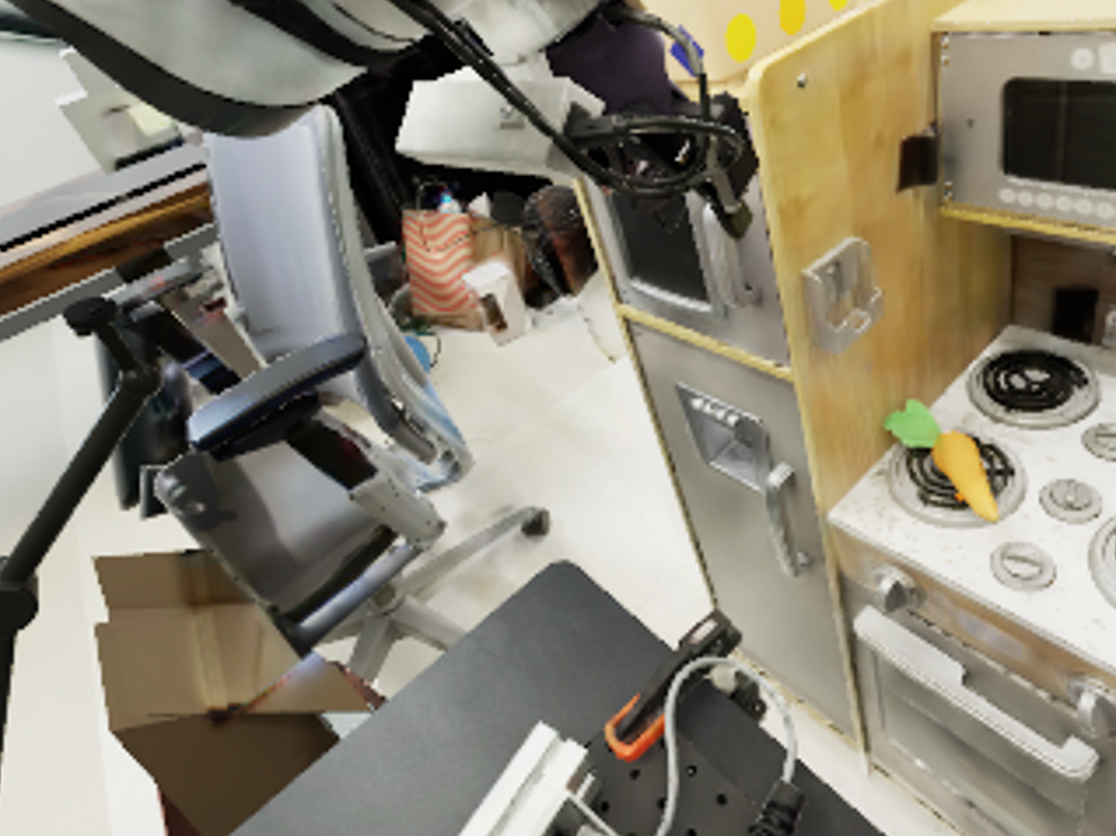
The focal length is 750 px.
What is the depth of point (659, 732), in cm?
47.1
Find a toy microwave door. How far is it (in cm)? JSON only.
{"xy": [1016, 131], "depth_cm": 65.7}
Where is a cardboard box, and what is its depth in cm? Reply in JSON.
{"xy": [194, 666], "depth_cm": 85.5}
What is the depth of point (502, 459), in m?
1.89
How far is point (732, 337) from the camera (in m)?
0.73
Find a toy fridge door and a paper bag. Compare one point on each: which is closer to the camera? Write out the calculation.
Toy fridge door: at (736, 491), depth ≈ 91.4 cm
Paper bag: at (435, 239), depth ≈ 234.7 cm
Depths: 91.4 < 234.7
Closer: toy fridge door
